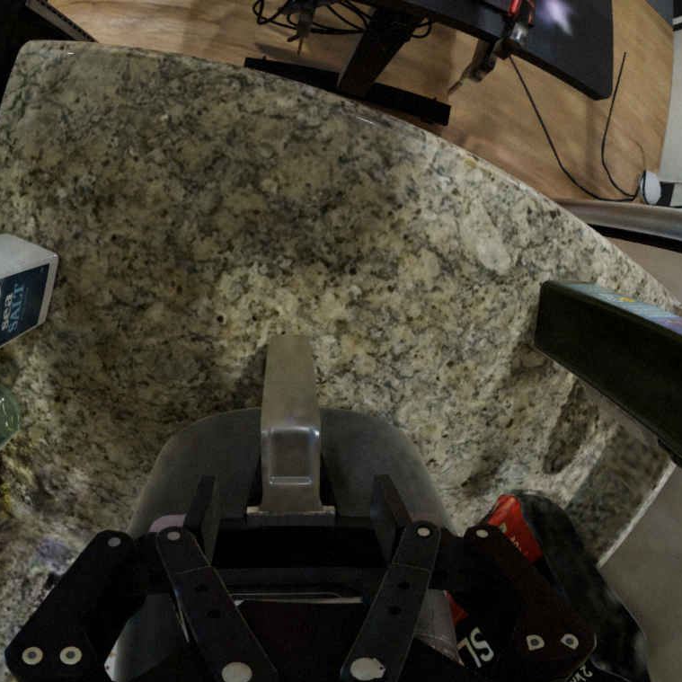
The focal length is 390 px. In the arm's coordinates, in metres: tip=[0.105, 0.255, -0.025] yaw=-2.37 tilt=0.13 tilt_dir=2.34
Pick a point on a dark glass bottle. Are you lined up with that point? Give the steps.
Dark glass bottle: at (641, 358)
Going straight down, the gripper lands at: (293, 438)
Offset right in the picture ≈ 0.242 m
Offset up in the picture ≈ 0.037 m
Picture right, in the arm's axes = (cos(yaw), sin(yaw)) = (cos(-2.37), sin(-2.37)) = (-0.717, -0.697)
Picture up, in the arm's axes = (-sin(yaw), cos(yaw)) = (0.697, -0.717)
Move = offset right × picture right + offset up × picture up = 0.242 × (-0.717, -0.697) + 0.037 × (0.697, -0.717) = (-0.148, -0.195) m
New position = tip + move = (0.105, 0.255) + (-0.148, -0.195) = (-0.043, 0.060) m
Length of the move = √((-0.148)² + (-0.195)²) = 0.245 m
Lined up (within 0.02 m)? 0.245 ≥ 0.02, so no
